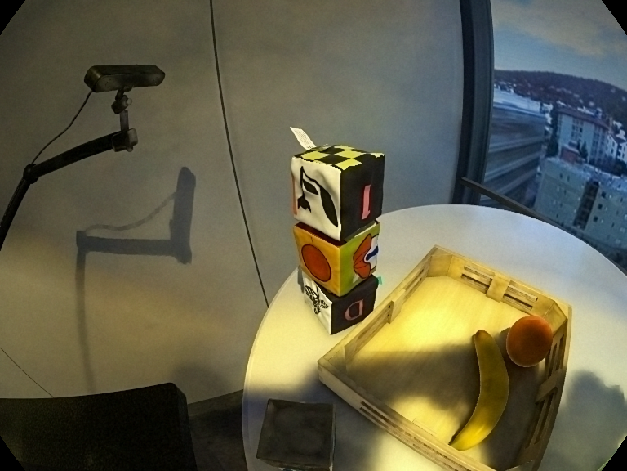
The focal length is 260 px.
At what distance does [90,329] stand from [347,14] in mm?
1476

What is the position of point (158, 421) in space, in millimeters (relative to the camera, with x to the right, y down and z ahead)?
(-228, 274, 259)

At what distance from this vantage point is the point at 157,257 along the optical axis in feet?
2.392

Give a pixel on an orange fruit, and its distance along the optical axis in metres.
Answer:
(527,344), 0.220 metres

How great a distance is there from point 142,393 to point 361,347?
0.359 meters

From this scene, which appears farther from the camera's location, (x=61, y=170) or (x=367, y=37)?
(x=367, y=37)

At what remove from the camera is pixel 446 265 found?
0.410 meters

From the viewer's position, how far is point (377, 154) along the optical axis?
0.254 metres

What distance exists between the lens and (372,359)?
0.307 metres

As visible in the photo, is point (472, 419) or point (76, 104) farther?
point (76, 104)

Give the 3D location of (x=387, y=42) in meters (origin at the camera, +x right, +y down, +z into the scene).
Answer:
(0.252, -0.656, 0.677)

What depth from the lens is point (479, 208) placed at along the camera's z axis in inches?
24.99

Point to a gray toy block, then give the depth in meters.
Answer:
(295, 428), 0.155 meters

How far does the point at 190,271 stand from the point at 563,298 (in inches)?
40.45

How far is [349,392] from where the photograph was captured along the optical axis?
238 mm

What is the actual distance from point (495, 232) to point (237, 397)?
144.3cm

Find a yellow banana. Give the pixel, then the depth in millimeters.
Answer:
(493, 386), 205 millimeters

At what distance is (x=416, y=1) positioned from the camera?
61.3cm

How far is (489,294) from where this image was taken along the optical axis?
35.9cm

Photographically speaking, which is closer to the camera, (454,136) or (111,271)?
(111,271)
